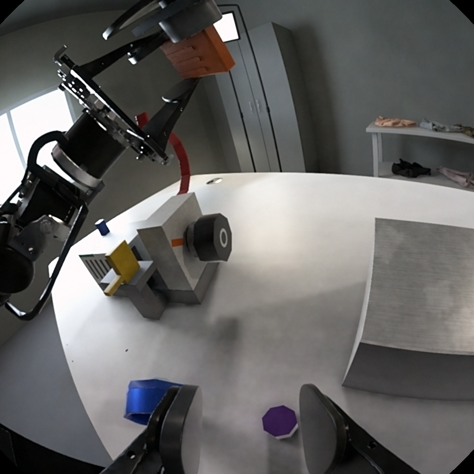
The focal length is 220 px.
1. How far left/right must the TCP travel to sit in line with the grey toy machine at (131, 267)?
left: 12.4 cm
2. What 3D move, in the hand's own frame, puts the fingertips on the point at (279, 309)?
right: 4.7 cm; down: 5.1 cm; forward: 16.6 cm
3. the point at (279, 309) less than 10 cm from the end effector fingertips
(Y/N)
N
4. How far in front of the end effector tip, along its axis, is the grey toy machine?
about 14.3 cm
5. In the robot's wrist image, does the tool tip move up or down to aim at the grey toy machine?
up
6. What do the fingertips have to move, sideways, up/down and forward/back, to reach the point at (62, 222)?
left: 15.8 cm; up: 7.2 cm; forward: 7.8 cm
